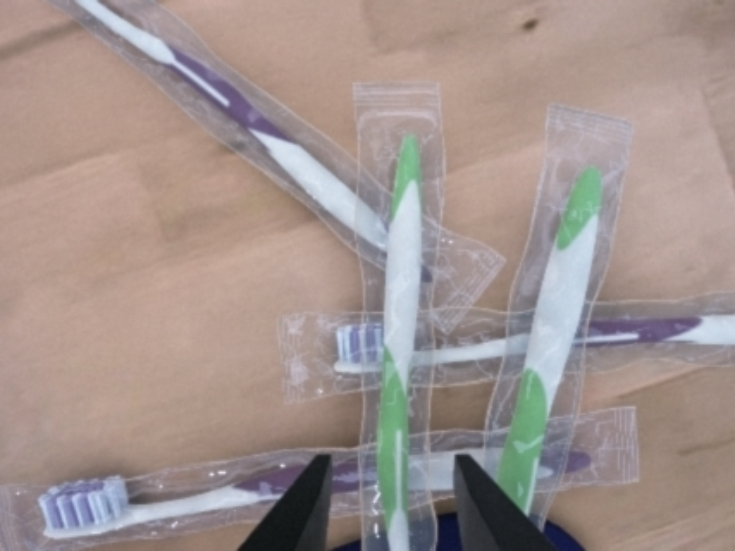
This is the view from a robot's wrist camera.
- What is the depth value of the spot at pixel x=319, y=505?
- Estimated at 75 mm.
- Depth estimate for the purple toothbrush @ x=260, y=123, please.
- It's 114 mm away.
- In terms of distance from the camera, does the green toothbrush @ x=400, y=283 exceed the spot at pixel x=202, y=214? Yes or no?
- no
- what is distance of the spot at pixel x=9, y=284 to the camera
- Around 136 mm.
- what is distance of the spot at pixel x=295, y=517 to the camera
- I'd say 69 mm.
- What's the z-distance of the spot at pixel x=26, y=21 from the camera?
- Maybe 135 mm.
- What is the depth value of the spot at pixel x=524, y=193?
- I'd estimate 126 mm.
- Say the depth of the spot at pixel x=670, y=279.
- The camera is 123 mm from the spot at pixel x=670, y=279.
